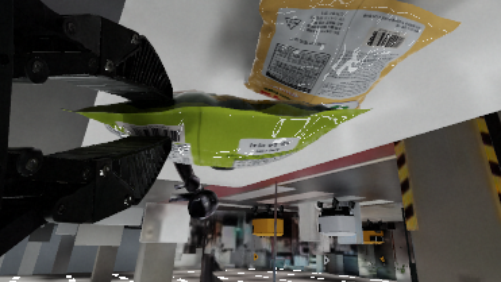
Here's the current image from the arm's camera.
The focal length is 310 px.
Seen from the camera, the yellow snack bag at [331, 53] lies at a depth of 28.5 cm.
Lining the jaws up with the yellow snack bag at [331, 53] requires a translation of 12.4 cm right and 6.0 cm up.
